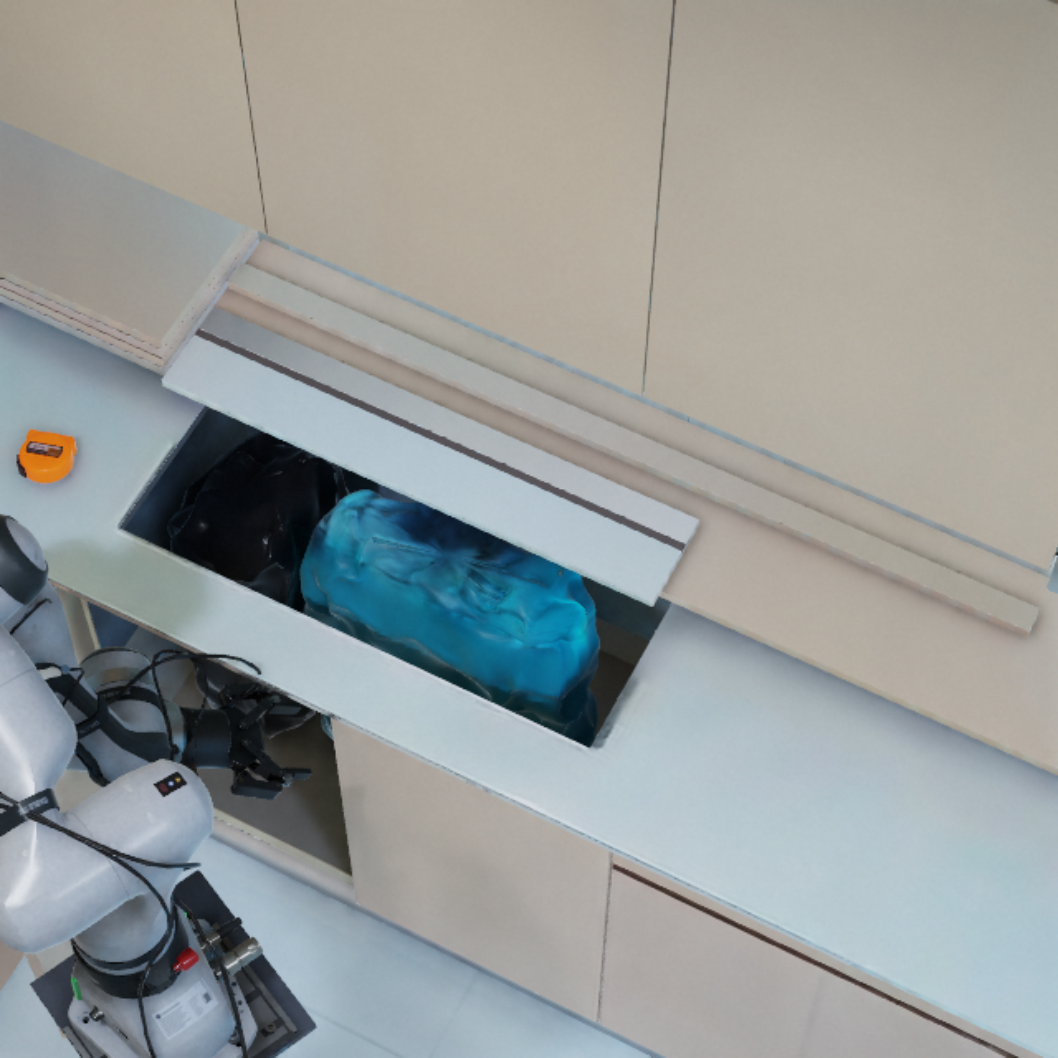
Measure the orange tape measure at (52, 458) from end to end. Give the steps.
Actual size ≈ 6.8 cm
Opposite edges: (20, 450), (72, 464)
Size in pixels = √((72 - 20)² + (464 - 450)²) = 54 px
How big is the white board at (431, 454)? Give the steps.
Actual size ≈ 71.4 cm
Opposite edges: (185, 345), (676, 563)
Size in pixels = √((676 - 185)² + (563 - 345)²) = 537 px
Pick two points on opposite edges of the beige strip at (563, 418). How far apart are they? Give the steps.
Actual size ≈ 114.6 cm
Opposite edges: (233, 275), (1033, 623)
Size in pixels = √((1033 - 233)² + (623 - 275)²) = 872 px
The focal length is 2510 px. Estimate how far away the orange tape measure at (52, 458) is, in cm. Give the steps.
Distance from the camera = focal length · actual size / size in pixels = 2510 · 6.8 / 54 = 316.1 cm
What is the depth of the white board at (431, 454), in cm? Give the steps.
Distance from the camera = focal length · actual size / size in pixels = 2510 · 71.4 / 537 = 333.7 cm
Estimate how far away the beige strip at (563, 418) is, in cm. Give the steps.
Distance from the camera = focal length · actual size / size in pixels = 2510 · 114.6 / 872 = 329.9 cm
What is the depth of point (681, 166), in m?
2.310
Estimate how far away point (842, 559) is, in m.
3.165
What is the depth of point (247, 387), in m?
3.274
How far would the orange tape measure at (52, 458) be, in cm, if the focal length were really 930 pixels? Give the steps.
Distance from the camera = focal length · actual size / size in pixels = 930 · 6.8 / 54 = 117.1 cm
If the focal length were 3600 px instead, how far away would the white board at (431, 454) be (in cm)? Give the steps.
Distance from the camera = focal length · actual size / size in pixels = 3600 · 71.4 / 537 = 478.7 cm
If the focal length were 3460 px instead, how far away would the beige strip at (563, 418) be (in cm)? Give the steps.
Distance from the camera = focal length · actual size / size in pixels = 3460 · 114.6 / 872 = 454.7 cm
